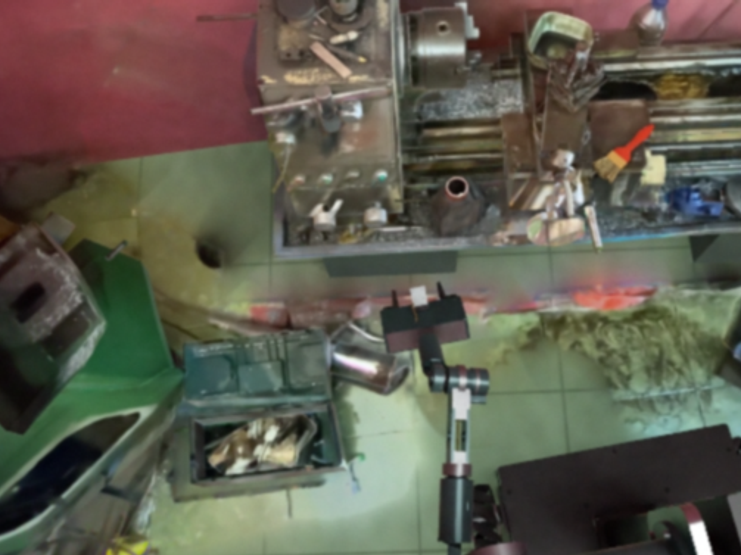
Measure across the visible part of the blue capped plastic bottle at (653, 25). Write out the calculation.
Actual span ≈ 7.5 cm
Edges: (632, 15), (665, 32)
Apparent span = √((665 − 632)² + (32 − 15)²) = 37 px
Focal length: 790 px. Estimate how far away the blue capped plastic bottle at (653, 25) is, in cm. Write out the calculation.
Depth = focal length × actual span / apparent span = 790 × 7.5 / 37 = 160.1 cm
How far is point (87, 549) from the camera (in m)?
2.018
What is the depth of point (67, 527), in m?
2.037
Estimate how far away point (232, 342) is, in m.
2.090
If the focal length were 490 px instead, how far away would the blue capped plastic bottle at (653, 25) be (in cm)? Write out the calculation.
Depth = focal length × actual span / apparent span = 490 × 7.5 / 37 = 99.3 cm
